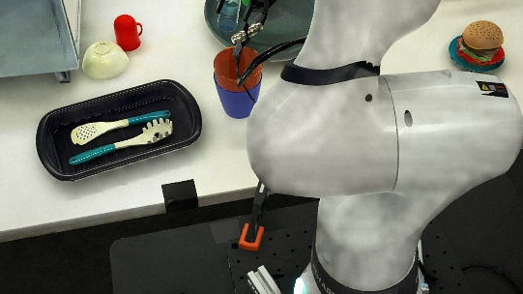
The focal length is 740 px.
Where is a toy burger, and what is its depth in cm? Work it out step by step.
Position in the image: (475, 50)
Endpoints: (480, 20), (480, 66)
Span in pixels = 66 - 20 = 46 px
True span ≈ 8.0 cm
Distance = focal length * true span / span in pixels = 740 * 8.0 / 46 = 128.7 cm
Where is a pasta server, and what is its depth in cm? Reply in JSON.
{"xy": [147, 135], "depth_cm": 118.8}
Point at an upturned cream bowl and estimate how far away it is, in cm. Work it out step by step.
Position in the image: (116, 62)
Endpoints: (83, 60), (128, 60)
Span in pixels = 128 - 83 = 45 px
True span ≈ 7.7 cm
Distance = focal length * true span / span in pixels = 740 * 7.7 / 45 = 126.6 cm
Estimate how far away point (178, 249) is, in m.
1.04
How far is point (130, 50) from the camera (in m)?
1.33
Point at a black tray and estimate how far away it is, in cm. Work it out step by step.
Position in the image: (136, 102)
Endpoints: (37, 153), (198, 104)
Span in pixels = sqrt((198 - 37)^2 + (153 - 104)^2) = 168 px
True span ≈ 25.9 cm
Distance = focal length * true span / span in pixels = 740 * 25.9 / 168 = 114.1 cm
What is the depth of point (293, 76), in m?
0.64
